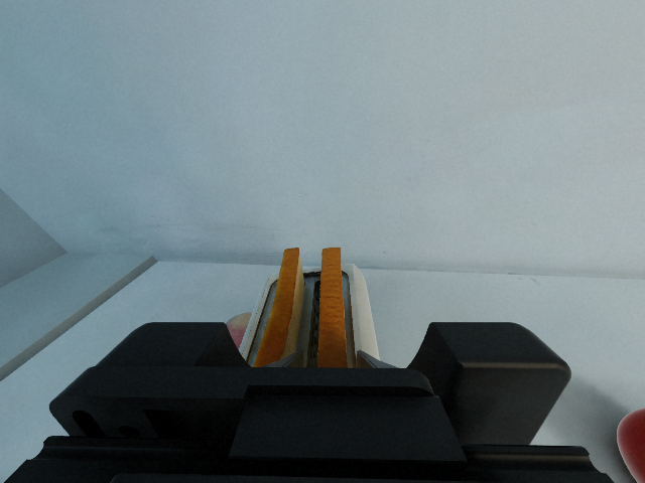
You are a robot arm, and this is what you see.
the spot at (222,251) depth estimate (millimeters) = 618
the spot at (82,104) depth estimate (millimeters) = 461
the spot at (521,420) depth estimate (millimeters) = 43
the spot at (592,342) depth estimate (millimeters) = 289
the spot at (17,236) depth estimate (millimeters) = 798
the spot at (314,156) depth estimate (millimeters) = 386
